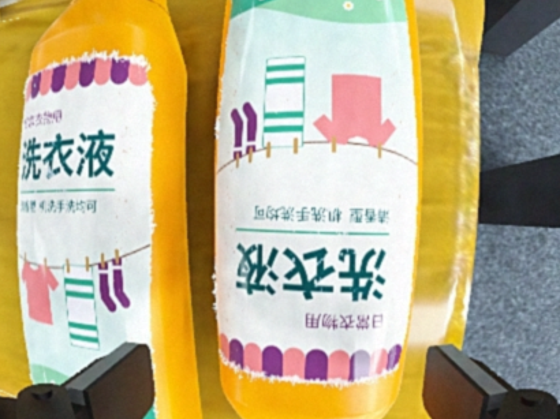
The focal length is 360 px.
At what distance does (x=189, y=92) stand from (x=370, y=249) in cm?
13.6

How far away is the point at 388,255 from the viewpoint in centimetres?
11.9

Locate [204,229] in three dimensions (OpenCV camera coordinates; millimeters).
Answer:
(-41, 11, 191)

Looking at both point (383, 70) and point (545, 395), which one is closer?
point (545, 395)

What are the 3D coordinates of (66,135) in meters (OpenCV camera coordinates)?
(-0.085, -0.029, 0.124)

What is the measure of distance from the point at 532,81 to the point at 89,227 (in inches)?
46.57

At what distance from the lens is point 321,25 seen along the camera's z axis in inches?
4.74

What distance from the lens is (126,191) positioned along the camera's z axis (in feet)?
0.417

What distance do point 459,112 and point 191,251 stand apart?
6.70 inches

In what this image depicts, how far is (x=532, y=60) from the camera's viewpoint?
0.862 m

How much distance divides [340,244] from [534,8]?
2.860 feet

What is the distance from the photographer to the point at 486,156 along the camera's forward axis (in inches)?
34.23

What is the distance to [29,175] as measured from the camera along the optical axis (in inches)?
5.05

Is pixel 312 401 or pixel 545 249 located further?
pixel 545 249

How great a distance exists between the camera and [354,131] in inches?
4.67

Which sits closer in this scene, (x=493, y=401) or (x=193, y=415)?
(x=493, y=401)

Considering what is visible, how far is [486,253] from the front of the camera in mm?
867
